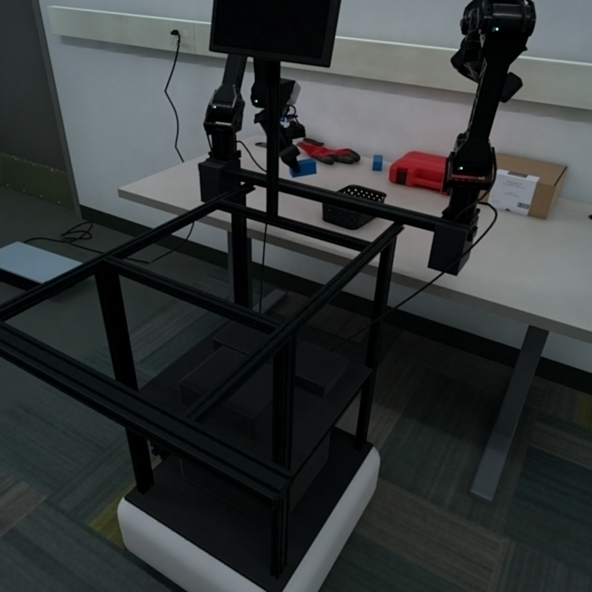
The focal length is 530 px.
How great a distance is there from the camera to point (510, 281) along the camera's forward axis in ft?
4.295

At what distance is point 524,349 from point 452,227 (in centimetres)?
75.2

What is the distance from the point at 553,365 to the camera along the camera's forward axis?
2093 millimetres

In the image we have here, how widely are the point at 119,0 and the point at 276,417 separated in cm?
226.7

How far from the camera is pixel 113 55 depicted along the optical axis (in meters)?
2.543

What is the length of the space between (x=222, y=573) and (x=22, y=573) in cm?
61.6

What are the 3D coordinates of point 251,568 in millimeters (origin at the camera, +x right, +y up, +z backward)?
(-98, -605, -1172)

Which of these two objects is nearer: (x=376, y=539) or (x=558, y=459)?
(x=376, y=539)

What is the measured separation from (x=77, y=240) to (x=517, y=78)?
2.538 metres

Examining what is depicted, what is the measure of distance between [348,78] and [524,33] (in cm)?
121.6

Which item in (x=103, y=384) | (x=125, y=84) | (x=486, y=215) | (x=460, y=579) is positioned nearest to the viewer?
(x=103, y=384)

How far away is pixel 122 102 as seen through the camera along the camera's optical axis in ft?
8.697

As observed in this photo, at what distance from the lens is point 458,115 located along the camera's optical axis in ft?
6.083

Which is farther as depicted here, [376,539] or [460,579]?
[376,539]

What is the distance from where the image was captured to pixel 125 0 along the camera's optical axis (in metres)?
2.360

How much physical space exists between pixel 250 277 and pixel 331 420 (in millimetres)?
1163

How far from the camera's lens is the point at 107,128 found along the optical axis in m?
2.791

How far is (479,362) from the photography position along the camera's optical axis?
2.218 meters

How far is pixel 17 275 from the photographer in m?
2.525

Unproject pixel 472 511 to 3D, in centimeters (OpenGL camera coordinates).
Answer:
(53.9, -65.9, -161.0)

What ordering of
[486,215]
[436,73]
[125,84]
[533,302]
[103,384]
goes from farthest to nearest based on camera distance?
1. [125,84]
2. [436,73]
3. [486,215]
4. [533,302]
5. [103,384]

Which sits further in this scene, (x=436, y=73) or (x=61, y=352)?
(x=436, y=73)

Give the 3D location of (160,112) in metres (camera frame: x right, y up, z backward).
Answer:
(-0.656, 0.888, -2.553)
